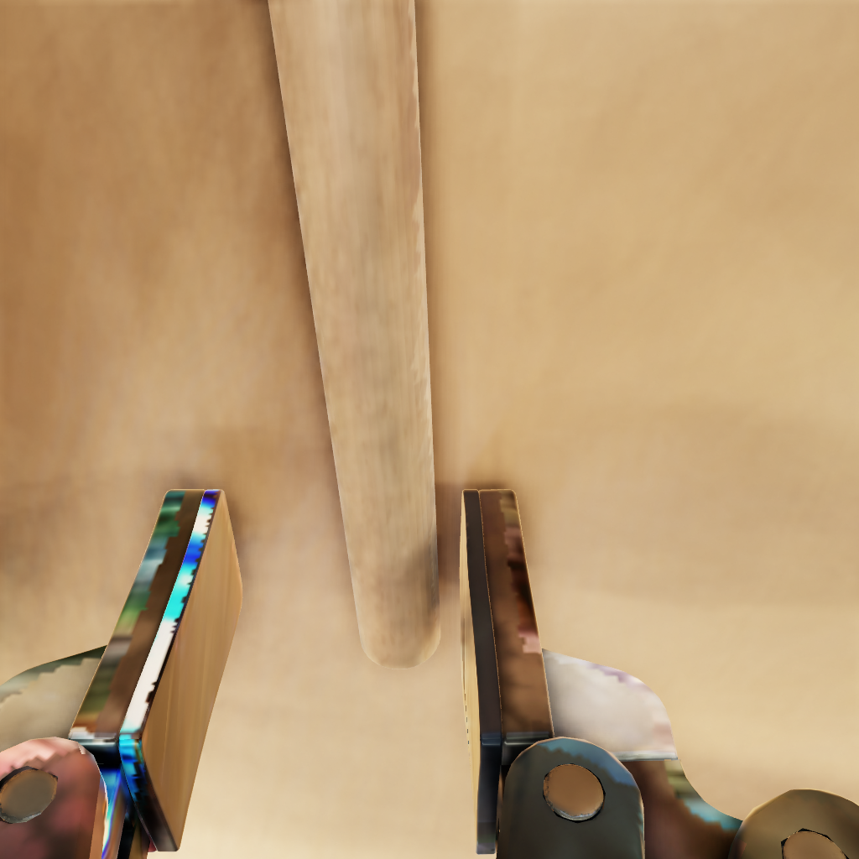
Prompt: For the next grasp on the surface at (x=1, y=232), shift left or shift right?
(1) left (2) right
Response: (1)

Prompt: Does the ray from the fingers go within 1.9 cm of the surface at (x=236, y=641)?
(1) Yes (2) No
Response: (2)

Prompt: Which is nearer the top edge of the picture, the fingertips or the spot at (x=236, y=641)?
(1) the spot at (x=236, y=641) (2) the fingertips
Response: (2)

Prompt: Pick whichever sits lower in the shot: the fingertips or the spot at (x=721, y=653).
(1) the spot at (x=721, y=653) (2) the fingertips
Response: (1)

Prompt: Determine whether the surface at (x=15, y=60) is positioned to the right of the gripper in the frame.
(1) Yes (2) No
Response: (2)

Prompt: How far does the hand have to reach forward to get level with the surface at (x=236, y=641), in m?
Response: 0.006 m

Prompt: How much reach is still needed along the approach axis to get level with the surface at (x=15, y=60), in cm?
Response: 0.5 cm

